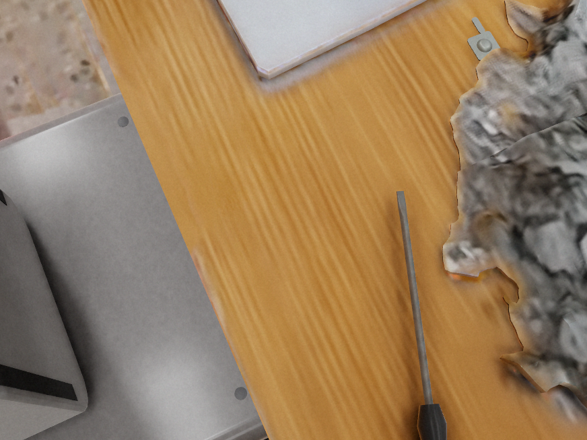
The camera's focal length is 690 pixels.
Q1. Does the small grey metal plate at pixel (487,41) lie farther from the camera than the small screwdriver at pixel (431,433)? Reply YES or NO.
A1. YES

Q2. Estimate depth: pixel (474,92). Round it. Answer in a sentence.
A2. The depth of pixel (474,92) is 24 centimeters.

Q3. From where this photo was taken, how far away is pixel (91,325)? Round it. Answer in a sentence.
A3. Pixel (91,325) sits 66 centimeters from the camera.

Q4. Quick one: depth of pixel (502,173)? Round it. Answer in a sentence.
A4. Pixel (502,173) appears at a camera distance of 23 centimeters.

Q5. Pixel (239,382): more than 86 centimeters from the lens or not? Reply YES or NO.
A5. NO

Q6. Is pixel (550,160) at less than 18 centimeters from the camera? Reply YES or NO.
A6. NO

